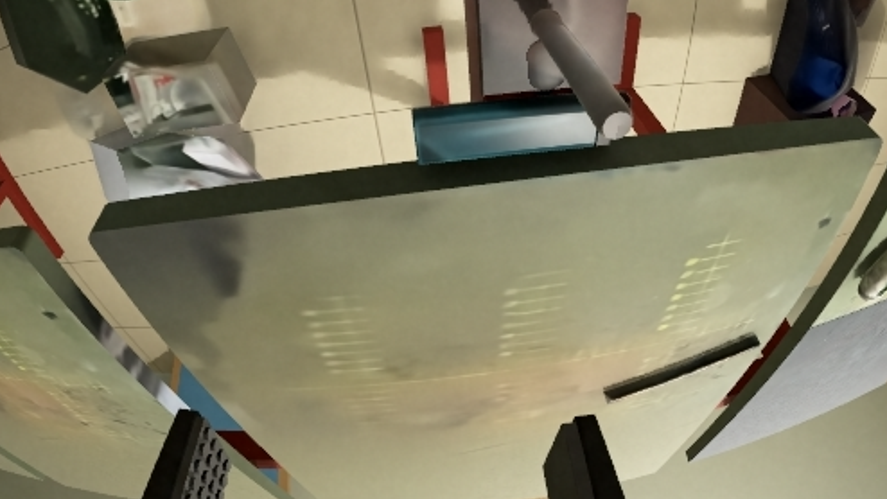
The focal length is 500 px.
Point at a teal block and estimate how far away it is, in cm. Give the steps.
Location: (496, 124)
Edge pixels: (507, 98), (513, 154)
Size in the image = sqrt((513 - 507)^2 + (154 - 98)^2) = 56 px
Physical size ≈ 2.1 cm
Depth = focal length * physical size / size in the image = 500 * 2.1 / 56 = 18.8 cm
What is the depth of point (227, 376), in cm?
27.3
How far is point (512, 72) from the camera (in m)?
0.168
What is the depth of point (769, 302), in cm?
25.8
